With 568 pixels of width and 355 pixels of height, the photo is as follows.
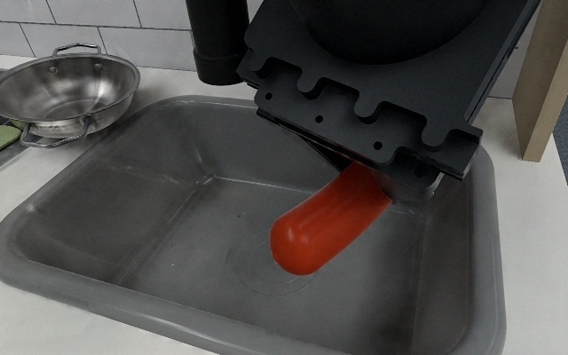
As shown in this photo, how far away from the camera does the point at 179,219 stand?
0.985 feet

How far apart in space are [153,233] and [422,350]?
0.193 metres

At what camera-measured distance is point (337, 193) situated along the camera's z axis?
16.6 centimetres

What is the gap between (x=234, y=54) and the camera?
0.515ft

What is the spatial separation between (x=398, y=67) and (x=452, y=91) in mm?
16

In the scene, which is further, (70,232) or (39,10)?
(39,10)

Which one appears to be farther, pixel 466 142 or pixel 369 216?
pixel 369 216

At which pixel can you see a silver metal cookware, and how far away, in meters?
[39, 88], 0.303 meters

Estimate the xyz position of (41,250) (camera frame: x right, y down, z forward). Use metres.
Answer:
(-0.133, 0.040, 0.216)

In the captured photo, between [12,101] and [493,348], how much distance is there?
32.4cm

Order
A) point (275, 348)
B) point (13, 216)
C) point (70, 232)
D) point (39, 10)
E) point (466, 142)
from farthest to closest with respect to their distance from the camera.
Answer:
point (39, 10), point (70, 232), point (13, 216), point (275, 348), point (466, 142)

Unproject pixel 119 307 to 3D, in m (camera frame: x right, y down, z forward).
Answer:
(-0.067, 0.053, 0.161)

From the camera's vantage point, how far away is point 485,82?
0.336ft

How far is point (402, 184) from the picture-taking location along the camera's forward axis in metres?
0.120

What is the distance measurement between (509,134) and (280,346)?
196mm

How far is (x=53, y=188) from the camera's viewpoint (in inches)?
8.97

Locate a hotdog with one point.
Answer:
(353, 209)

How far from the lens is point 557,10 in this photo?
0.205m

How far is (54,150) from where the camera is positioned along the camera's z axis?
27.0 centimetres
